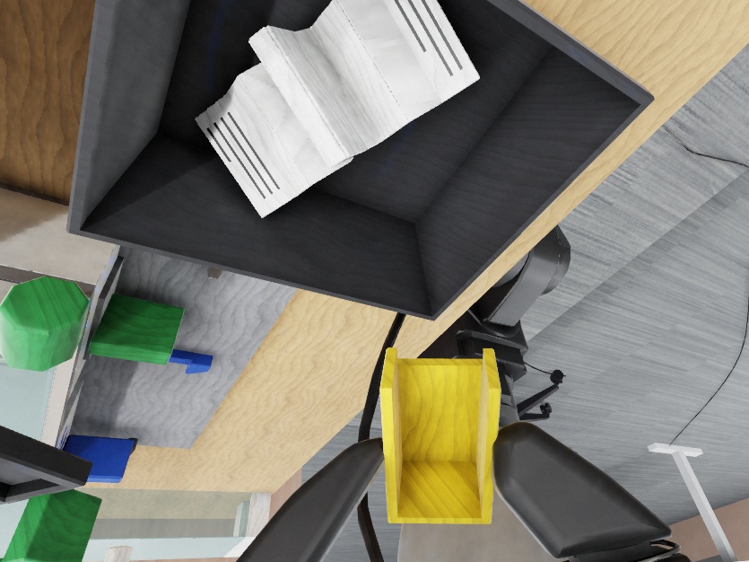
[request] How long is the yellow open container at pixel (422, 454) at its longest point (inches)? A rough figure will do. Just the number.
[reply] 2
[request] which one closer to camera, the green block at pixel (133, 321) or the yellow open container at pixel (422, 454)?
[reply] yellow open container
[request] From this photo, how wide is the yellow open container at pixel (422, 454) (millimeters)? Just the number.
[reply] 30
